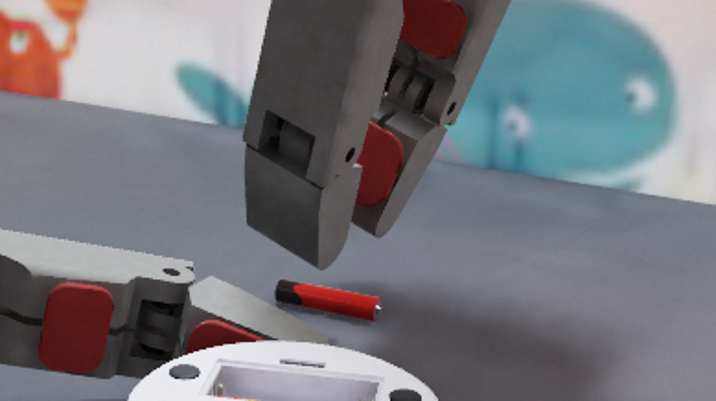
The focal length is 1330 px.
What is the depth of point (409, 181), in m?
0.53
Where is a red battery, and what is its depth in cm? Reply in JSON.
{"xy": [354, 306], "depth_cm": 53.4}
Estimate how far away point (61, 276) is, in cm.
42.1
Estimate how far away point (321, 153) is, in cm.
45.3
